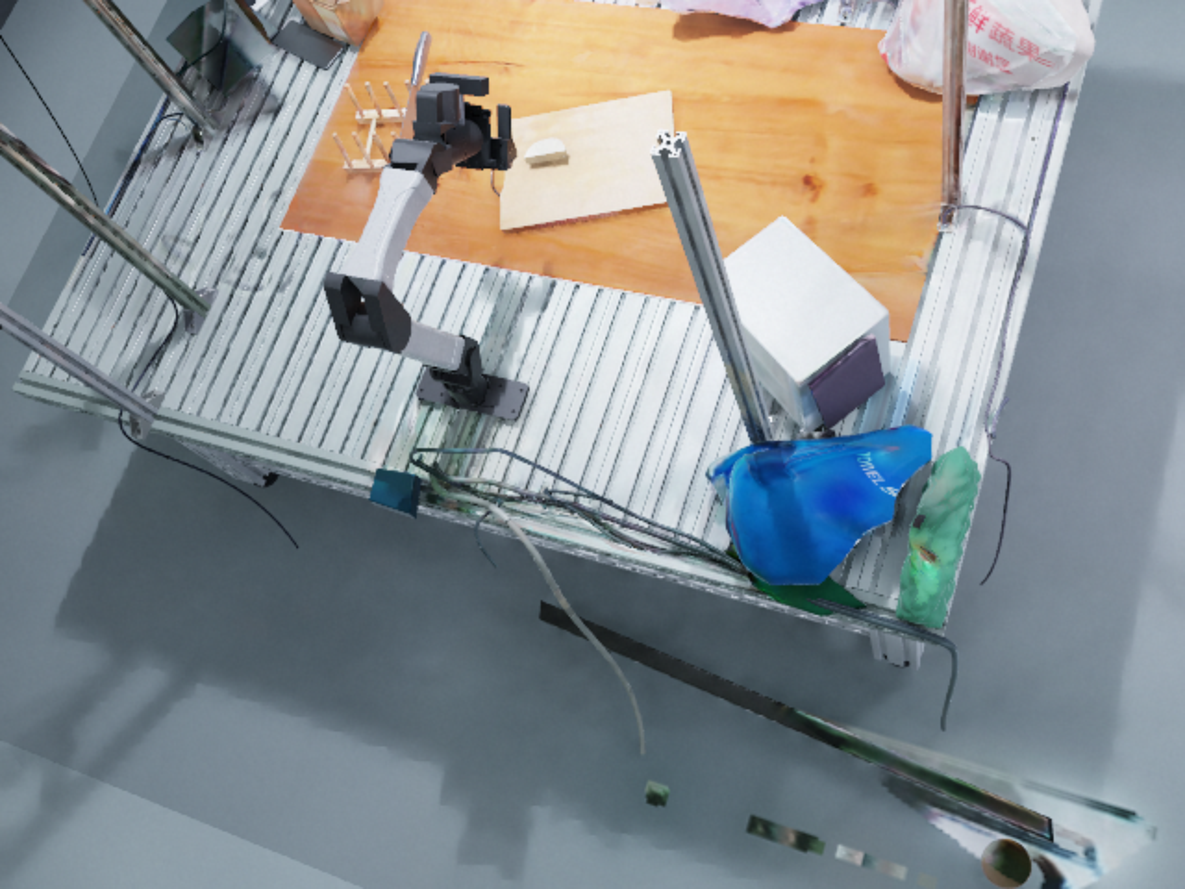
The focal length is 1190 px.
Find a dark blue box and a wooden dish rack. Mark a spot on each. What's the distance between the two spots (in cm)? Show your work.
Dark blue box: pixel (386, 491), depth ~ 201.0 cm
Wooden dish rack: pixel (376, 167), depth ~ 229.0 cm
Offset in the image plane ~ 61.6 cm
Depth offset = 229.0 - 201.0 = 28.0 cm
Total distance = sqrt(offset in the image plane**2 + depth offset**2) = sqrt(61.6**2 + 28.0**2) = 67.7 cm
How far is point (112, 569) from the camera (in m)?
3.02
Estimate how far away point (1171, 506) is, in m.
2.44
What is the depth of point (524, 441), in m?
2.02
